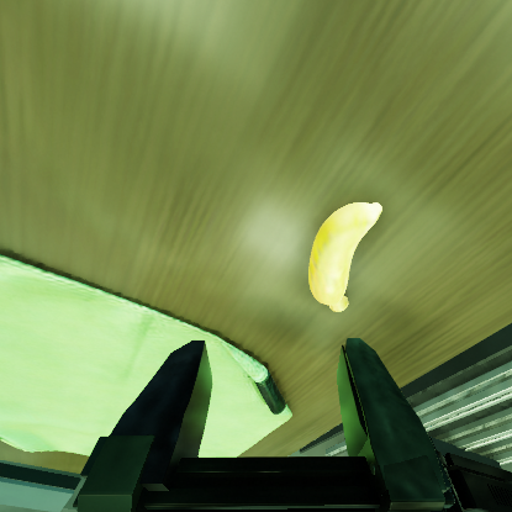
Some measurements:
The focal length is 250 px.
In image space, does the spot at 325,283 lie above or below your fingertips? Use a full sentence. The spot at 325,283 appears above the fingertips in the picture.
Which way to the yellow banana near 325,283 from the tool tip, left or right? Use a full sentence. In the photo, the yellow banana near 325,283 is found to the right of the gripper.
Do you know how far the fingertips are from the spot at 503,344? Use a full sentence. From the end effector fingertips to the spot at 503,344 it is 25.7 cm.
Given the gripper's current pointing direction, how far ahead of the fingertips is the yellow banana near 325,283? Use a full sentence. Measured along the approach axis, the fingertips are short of the yellow banana near 325,283 by 2.7 cm.
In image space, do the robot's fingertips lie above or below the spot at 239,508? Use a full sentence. In the shot, the robot's fingertips are above the spot at 239,508.
